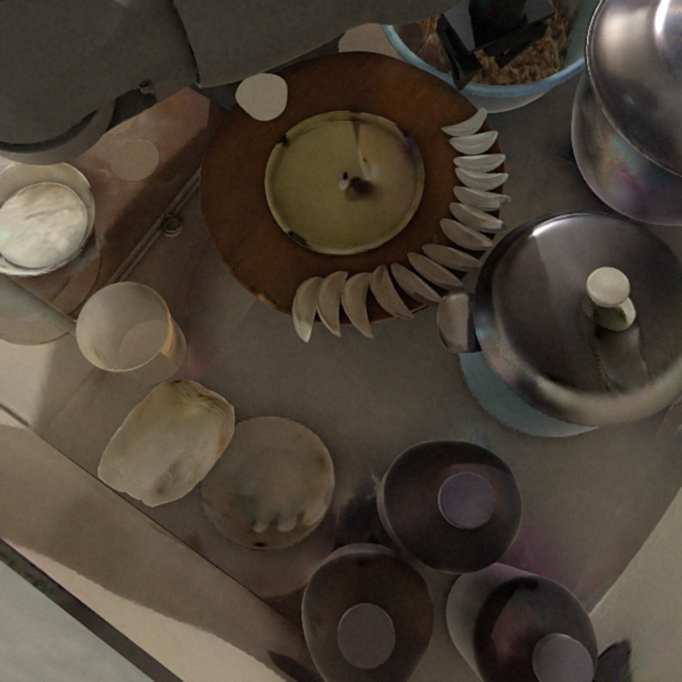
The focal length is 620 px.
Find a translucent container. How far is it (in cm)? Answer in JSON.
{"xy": [113, 324], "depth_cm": 86.2}
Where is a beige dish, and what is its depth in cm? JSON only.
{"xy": [264, 455], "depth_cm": 84.8}
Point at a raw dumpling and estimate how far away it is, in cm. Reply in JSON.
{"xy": [466, 128], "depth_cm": 80.6}
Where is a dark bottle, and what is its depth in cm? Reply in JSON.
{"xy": [373, 603], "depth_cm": 52.7}
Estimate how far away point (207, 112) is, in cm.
98.7
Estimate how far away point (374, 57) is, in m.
0.865
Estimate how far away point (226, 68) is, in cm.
46.6
